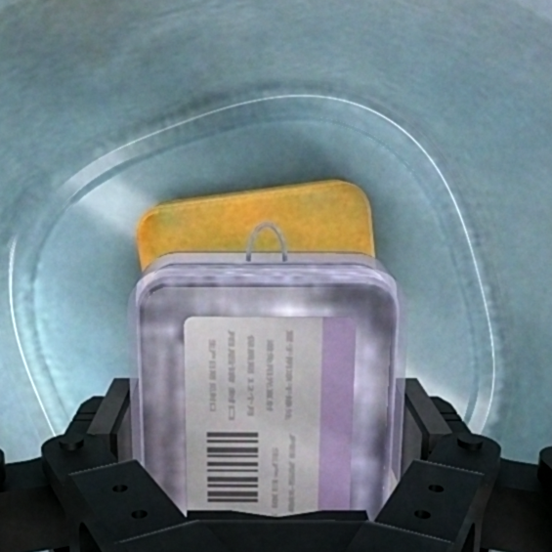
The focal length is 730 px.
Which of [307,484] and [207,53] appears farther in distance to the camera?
[207,53]

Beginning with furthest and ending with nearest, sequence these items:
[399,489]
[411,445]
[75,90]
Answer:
[75,90]
[411,445]
[399,489]

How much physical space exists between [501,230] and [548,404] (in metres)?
0.06

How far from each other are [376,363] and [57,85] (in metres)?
0.11

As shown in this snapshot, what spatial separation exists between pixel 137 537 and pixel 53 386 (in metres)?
0.17

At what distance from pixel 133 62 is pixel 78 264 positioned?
2.94 inches

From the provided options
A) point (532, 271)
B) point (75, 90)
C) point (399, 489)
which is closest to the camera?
point (399, 489)

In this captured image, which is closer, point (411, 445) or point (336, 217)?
point (411, 445)

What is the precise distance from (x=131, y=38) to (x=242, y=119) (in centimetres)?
5.5

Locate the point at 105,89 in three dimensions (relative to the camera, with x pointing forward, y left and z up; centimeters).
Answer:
(21.1, 5.0, 5.4)

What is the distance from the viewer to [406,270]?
9.87 inches

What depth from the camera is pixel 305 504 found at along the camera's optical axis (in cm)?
17.5

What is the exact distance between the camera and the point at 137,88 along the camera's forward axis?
0.713 feet

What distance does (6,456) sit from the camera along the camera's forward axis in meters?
0.24

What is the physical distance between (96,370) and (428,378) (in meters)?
0.12

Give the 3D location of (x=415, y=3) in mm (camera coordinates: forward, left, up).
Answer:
(179, -33, 65)

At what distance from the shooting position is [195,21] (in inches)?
7.60

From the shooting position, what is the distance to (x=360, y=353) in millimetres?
168

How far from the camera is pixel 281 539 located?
11.5cm

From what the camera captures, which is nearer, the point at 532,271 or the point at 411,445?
the point at 411,445

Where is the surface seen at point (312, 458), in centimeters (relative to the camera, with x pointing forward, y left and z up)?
(17.3, -0.9, -4.3)

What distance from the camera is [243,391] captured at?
0.554 ft

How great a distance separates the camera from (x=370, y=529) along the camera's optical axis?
0.340ft
